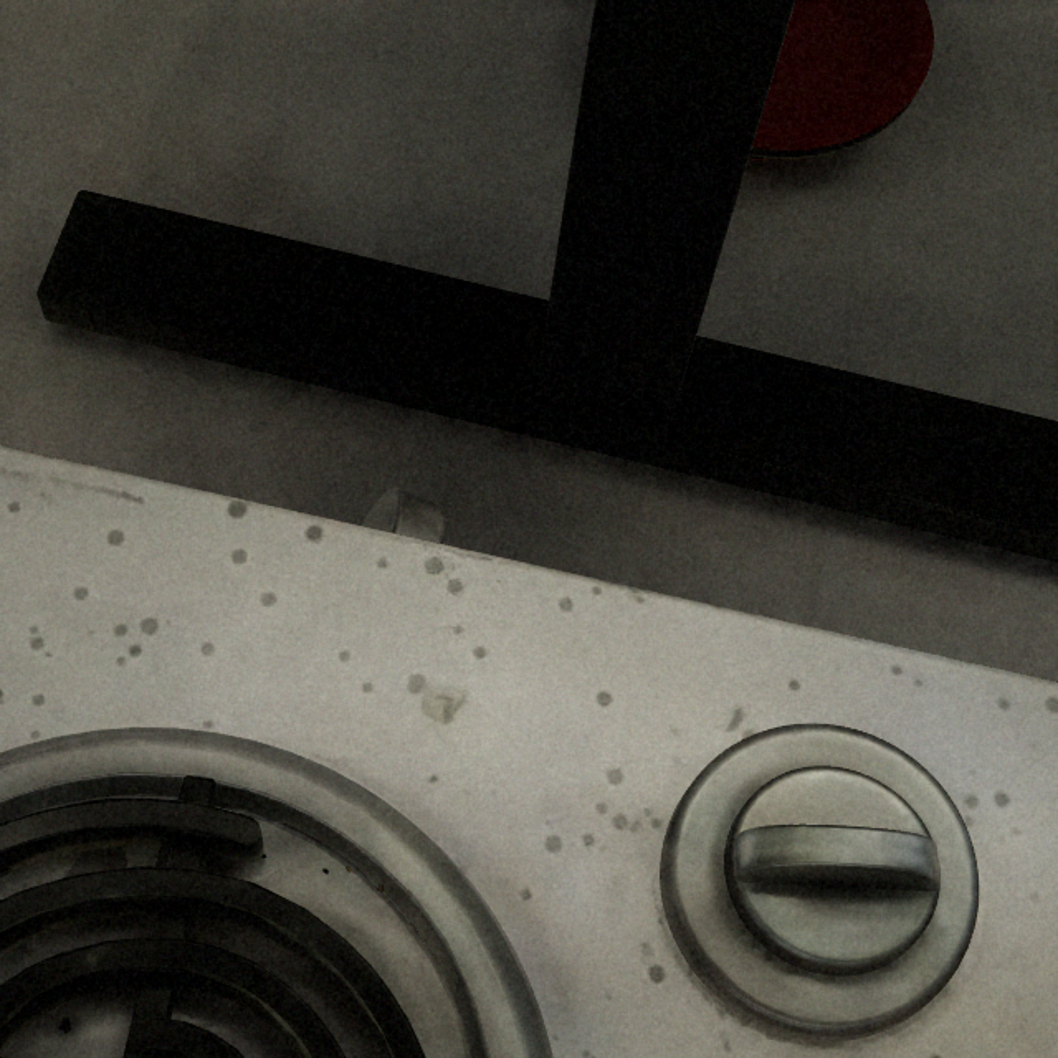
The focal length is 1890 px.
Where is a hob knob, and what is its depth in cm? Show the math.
Pixel: (814, 883)
Edges: (753, 792), (909, 948)
Apparent size = √((909 - 753)² + (948 - 792)²) = 221 px
Actual size ≈ 3.6 cm
Depth = focal length × actual size / apparent size = 1890 × 3.6 / 221 = 30.8 cm
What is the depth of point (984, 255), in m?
1.07
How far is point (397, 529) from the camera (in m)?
0.38
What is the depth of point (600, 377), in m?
0.94
